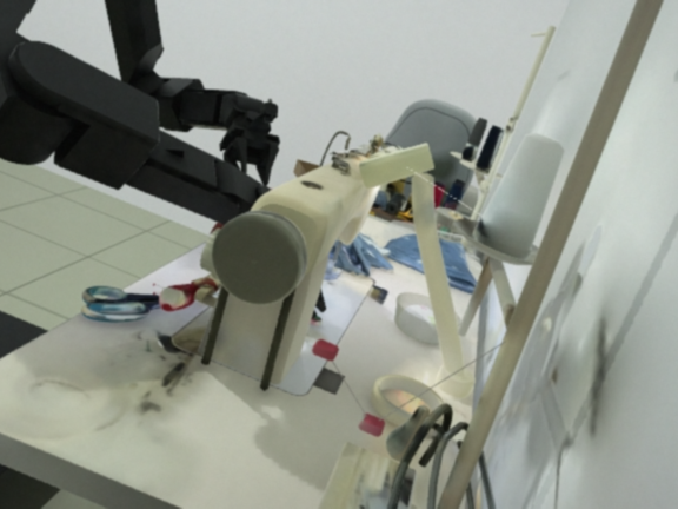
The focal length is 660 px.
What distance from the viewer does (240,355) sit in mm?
786

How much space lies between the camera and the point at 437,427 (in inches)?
22.01

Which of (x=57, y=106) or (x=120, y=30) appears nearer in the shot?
(x=57, y=106)

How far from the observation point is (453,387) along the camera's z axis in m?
0.893

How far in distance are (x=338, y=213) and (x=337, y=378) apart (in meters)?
0.215

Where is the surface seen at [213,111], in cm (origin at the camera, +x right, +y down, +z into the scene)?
(-25.9, -29.6, 138.9)

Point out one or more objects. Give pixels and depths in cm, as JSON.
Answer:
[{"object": "thread cone", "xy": [477, 137], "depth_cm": 176.0}, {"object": "cream sewing machine", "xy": [345, 196], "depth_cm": 83.4}, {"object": "handwheel", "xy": [260, 250], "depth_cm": 67.6}]

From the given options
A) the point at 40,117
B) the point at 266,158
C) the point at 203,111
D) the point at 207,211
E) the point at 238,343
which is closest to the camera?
the point at 40,117

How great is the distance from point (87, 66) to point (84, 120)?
0.249 feet

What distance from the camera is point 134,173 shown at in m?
0.818

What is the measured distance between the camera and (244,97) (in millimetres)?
1324

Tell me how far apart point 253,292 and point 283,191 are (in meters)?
0.130

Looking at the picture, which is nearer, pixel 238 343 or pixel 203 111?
pixel 238 343

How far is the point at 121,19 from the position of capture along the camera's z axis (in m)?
1.330

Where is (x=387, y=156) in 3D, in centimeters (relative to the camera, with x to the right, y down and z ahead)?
(6.7, -13.5, 90.7)

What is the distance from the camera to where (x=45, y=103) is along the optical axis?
0.722 m

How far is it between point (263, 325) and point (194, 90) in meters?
0.819

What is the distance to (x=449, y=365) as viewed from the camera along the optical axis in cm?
90.4
